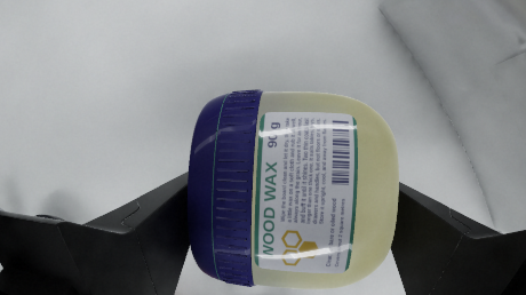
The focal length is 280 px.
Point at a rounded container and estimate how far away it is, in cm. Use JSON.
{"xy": [281, 198], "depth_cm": 8.0}
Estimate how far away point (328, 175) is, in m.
0.08
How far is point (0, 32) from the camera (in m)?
0.14
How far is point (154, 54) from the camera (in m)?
0.15
